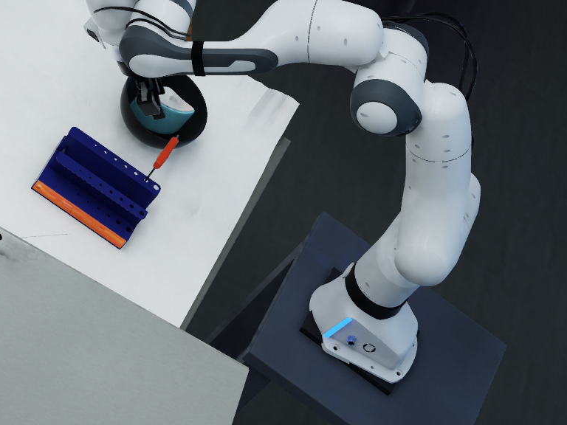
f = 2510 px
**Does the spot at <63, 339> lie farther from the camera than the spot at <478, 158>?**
No.

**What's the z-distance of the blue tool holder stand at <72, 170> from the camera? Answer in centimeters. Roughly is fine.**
The blue tool holder stand at <72, 170> has a depth from the camera of 429 centimetres.

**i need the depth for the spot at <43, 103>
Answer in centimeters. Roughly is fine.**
The spot at <43, 103> appears at a camera distance of 445 centimetres.

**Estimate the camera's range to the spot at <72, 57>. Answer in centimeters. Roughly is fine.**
The camera sees the spot at <72, 57> at a depth of 454 centimetres.

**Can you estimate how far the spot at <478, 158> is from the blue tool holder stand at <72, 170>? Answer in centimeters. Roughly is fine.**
The 3D distance between the blue tool holder stand at <72, 170> and the spot at <478, 158> comes to 212 centimetres.

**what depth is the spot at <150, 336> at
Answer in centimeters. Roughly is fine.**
The spot at <150, 336> has a depth from the camera of 405 centimetres.

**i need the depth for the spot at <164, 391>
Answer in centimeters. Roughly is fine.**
The camera depth at the spot at <164, 391> is 400 centimetres.

